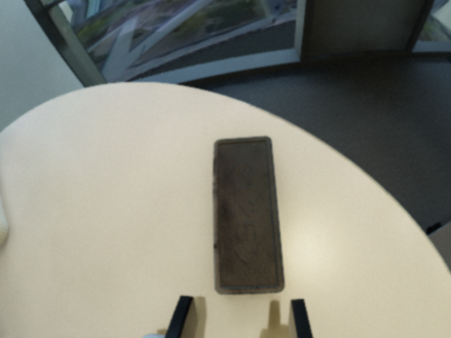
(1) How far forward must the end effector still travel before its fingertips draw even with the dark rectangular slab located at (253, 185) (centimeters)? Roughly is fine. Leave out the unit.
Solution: 9
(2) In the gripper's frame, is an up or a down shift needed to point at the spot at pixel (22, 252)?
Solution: down
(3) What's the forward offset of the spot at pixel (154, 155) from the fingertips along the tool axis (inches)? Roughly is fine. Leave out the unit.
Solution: 5
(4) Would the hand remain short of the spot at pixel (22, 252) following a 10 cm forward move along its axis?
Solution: Nope
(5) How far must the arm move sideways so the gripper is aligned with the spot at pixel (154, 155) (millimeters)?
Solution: left by 96
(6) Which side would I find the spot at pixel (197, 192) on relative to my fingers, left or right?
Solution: left
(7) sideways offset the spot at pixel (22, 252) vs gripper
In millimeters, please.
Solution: left by 273
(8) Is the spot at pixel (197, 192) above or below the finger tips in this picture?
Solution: Above
